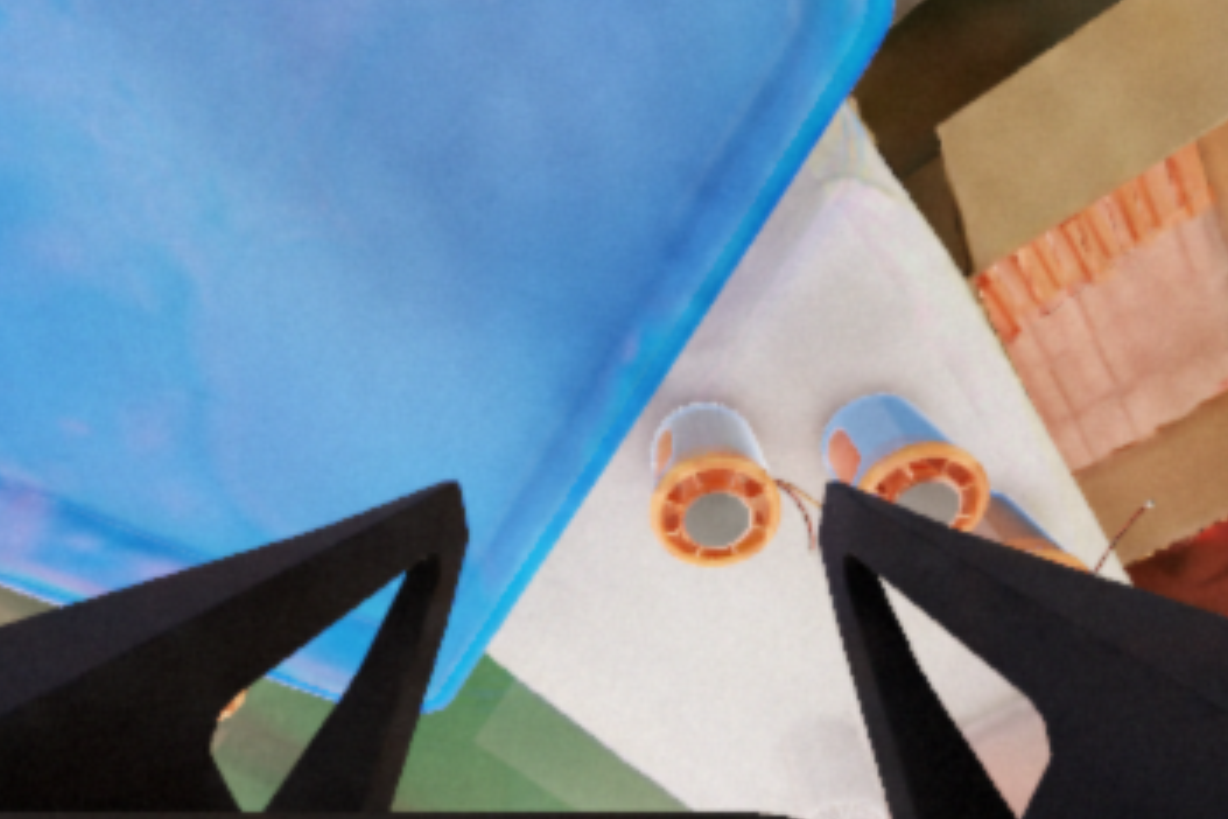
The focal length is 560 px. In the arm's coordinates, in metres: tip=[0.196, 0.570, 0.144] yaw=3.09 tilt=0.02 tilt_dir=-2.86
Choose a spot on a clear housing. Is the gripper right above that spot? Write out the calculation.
Clear housing: pixel (687, 421)
Going straight down, the gripper lands at: (642, 362)
Offset right in the picture ≈ 0.021 m
Offset up in the picture ≈ -0.054 m
Picture right, in the arm's axes = (cos(yaw), sin(yaw)) = (cos(3.09), sin(3.09)) = (-0.999, 0.052)
Picture up, in the arm's axes = (-sin(yaw), cos(yaw)) = (-0.052, -0.999)
Move = offset right × picture right + offset up × picture up = 0.021 × (-0.999, 0.052) + (-0.054) × (-0.052, -0.999) = (-0.018, 0.055) m
Target = tip + move = (0.196, 0.570) + (-0.018, 0.055) = (0.178, 0.625) m
Length of the move = √((-0.018)² + 0.055²) = 0.058 m
Lined up (within 0.02 m)? 0.058 ≥ 0.02, so no
